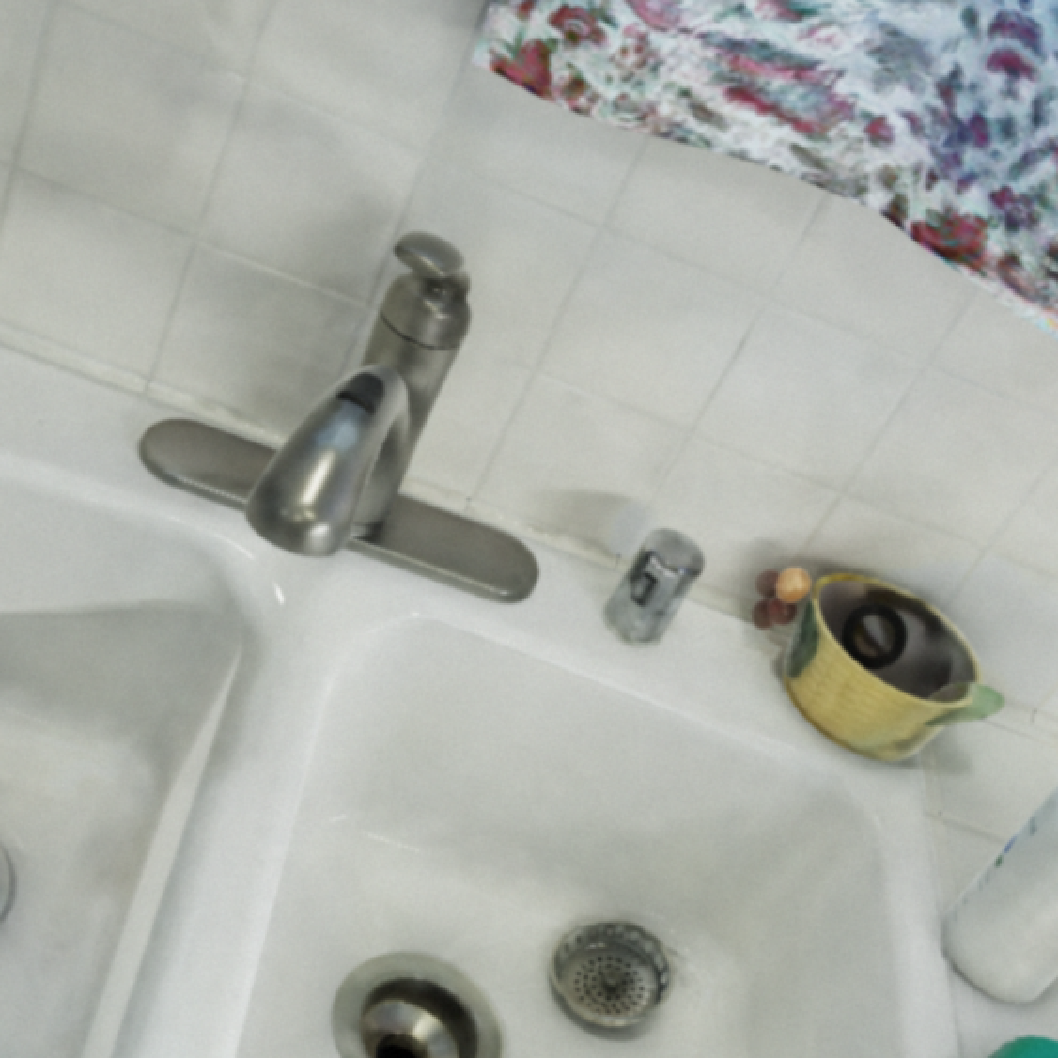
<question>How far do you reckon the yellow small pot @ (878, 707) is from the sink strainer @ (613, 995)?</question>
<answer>About 26.4 cm</answer>
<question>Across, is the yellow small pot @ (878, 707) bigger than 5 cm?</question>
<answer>Yes</answer>
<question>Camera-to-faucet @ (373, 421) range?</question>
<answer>About 80.5 cm</answer>
